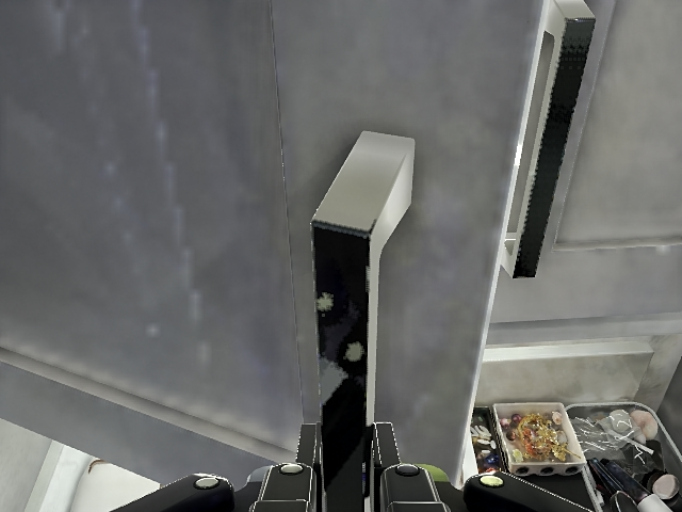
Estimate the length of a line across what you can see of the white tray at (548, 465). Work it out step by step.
Physical size ≈ 11.2 cm
Opposite edges: (500, 439), (577, 439)
Apparent size = 577 - 500 = 77 px
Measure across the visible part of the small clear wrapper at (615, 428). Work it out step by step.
Physical size ≈ 4.7 cm
Opposite edges: (606, 435), (632, 419)
Apparent size = √((632 - 606)² + (435 - 419)²) = 31 px
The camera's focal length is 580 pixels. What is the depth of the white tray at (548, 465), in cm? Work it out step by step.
Distance = focal length · physical size / apparent size = 580 · 11.2 / 77 = 84.4 cm
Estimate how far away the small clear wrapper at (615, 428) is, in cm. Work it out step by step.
Distance = focal length · physical size / apparent size = 580 · 4.7 / 31 = 87.9 cm
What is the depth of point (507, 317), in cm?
37.9
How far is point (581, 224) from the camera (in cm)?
34.7
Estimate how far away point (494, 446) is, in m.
0.855
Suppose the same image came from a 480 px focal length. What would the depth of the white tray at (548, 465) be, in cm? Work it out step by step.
Distance = focal length · physical size / apparent size = 480 · 11.2 / 77 = 69.8 cm
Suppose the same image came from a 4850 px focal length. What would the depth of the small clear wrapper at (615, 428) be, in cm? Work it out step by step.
Distance = focal length · physical size / apparent size = 4850 · 4.7 / 31 = 735.3 cm
